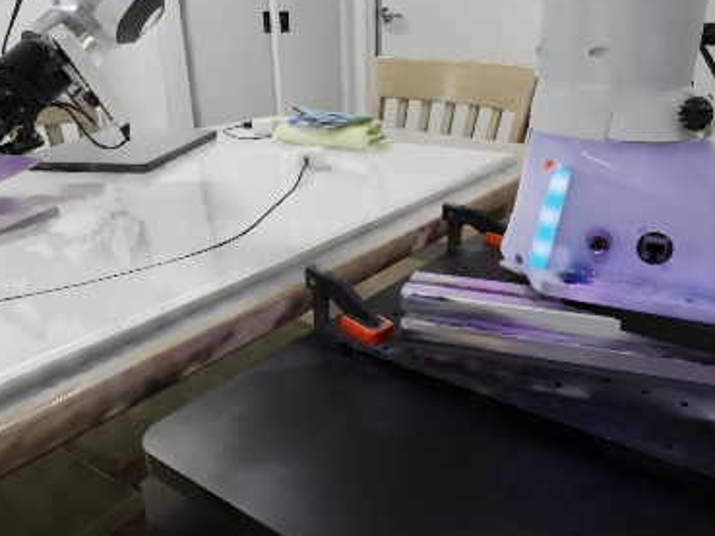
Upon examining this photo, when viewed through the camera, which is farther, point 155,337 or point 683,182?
point 155,337

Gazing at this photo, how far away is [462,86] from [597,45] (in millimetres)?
996

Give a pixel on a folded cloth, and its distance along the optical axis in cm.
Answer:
[347, 134], 106.5 cm

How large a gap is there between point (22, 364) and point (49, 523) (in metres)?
0.392

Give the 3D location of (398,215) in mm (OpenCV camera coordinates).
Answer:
(49, -62, 714)

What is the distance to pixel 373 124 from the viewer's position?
106.7 centimetres

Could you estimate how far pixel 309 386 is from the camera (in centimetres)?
43.8

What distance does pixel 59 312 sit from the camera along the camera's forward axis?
483 millimetres

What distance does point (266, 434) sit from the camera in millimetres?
389

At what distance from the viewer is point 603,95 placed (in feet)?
1.270

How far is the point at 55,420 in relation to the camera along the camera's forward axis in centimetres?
38.4

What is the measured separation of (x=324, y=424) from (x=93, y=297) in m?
0.239

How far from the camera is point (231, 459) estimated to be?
1.207 feet

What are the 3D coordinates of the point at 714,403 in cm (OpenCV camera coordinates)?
(23.5, 8.9, 38.1)

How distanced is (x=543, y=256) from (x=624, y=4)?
0.171 meters

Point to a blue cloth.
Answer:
(301, 120)

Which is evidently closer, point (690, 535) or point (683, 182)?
point (690, 535)

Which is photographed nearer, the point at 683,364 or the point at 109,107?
the point at 683,364

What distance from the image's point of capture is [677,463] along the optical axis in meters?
0.331
